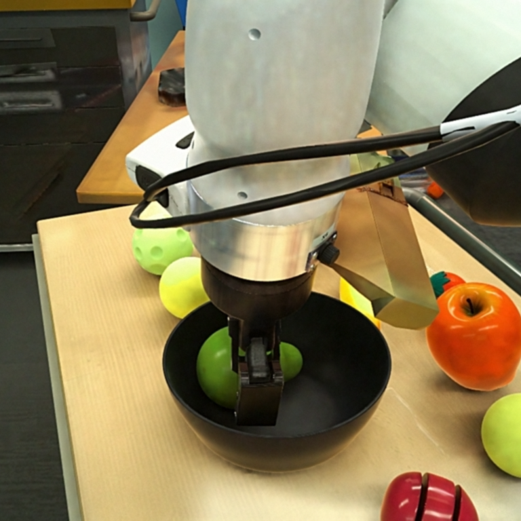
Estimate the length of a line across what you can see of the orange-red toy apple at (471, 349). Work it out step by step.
Actual size ≈ 8.2 cm
Edges: (458, 383), (495, 287)
Size in the image = √((495 − 458)² + (383 − 287)²) = 103 px
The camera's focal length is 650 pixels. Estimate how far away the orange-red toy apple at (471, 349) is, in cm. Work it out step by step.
Distance = focal length × actual size ÷ size in the image = 650 × 8.2 ÷ 103 = 51.7 cm
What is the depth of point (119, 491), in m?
0.462
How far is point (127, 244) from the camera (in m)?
0.751
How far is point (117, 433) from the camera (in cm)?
50.9
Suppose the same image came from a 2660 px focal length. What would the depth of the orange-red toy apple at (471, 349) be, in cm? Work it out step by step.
Distance = focal length × actual size ÷ size in the image = 2660 × 8.2 ÷ 103 = 211.8 cm
